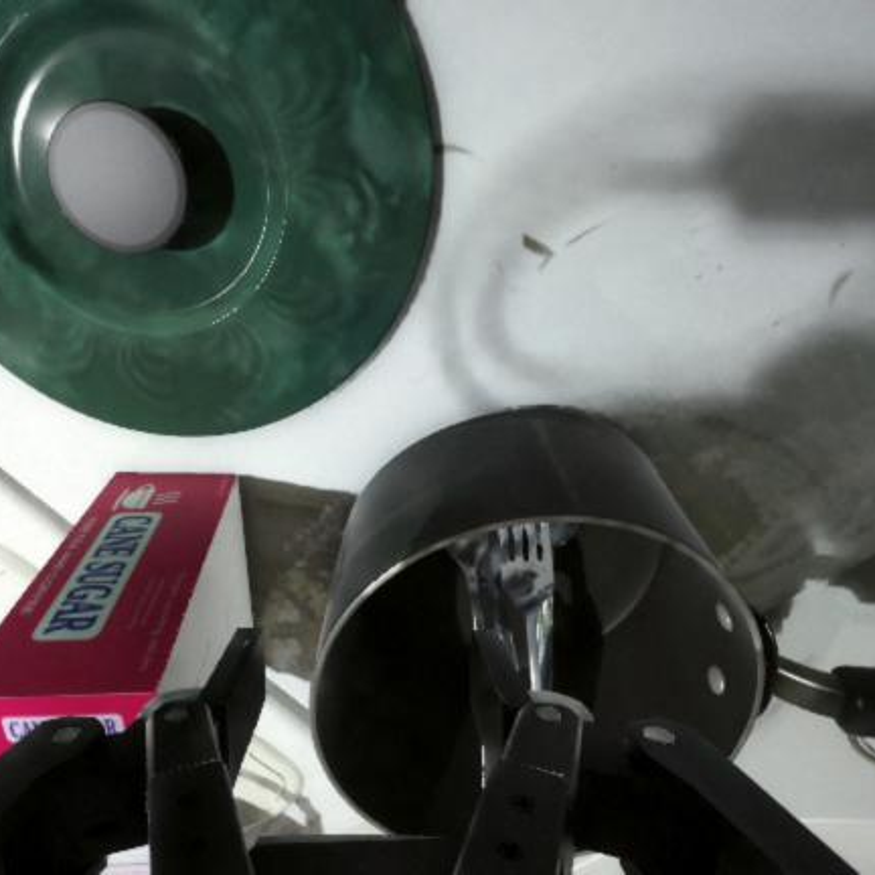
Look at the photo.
what sideways move puts the gripper in line with the fork seen at (519, 586), in inches?
Right: 3 inches
how far to strafe and how far to raise or lower to aim at point (732, 402)
[inches]
Right: 7 inches, up: 2 inches
what in-plane offset gets the end effector aligned with point (31, 171) in the wrist cam view
[inches]
Left: 5 inches, up: 6 inches
